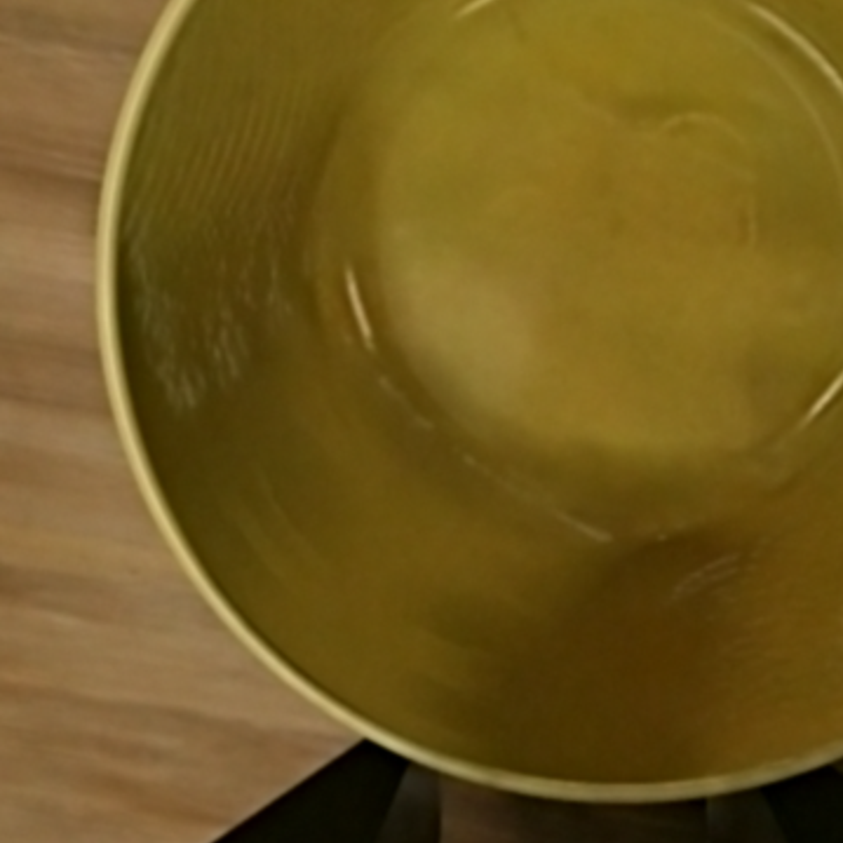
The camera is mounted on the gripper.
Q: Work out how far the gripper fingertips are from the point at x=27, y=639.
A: 100 millimeters
